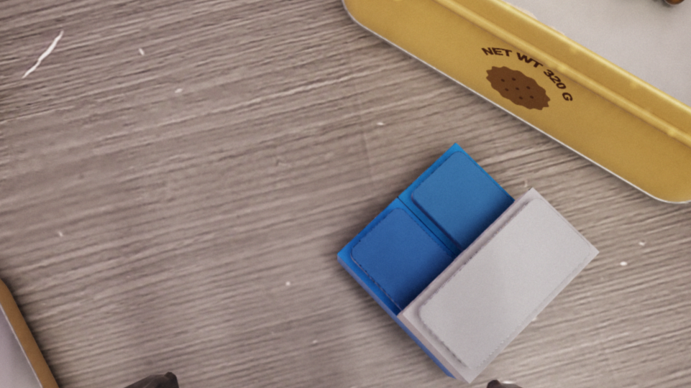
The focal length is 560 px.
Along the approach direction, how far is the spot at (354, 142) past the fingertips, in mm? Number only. 130
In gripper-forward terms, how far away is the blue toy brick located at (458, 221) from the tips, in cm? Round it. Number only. 8
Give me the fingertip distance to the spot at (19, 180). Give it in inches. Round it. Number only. 7
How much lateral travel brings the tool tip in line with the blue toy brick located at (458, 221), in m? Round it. right: 0.04
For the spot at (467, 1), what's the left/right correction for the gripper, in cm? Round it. right: 4
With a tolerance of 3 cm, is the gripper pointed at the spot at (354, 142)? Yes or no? Yes
